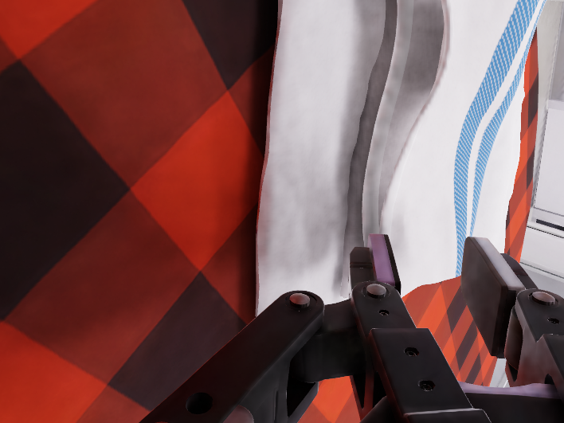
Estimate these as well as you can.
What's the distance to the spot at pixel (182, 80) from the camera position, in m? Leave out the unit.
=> 0.126
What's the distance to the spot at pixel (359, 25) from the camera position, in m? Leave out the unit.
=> 0.152
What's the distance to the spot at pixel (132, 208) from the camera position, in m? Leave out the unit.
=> 0.128
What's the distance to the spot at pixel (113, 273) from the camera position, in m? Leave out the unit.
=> 0.131
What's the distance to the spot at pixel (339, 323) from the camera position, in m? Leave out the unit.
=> 0.120
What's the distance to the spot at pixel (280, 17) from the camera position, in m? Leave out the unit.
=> 0.132
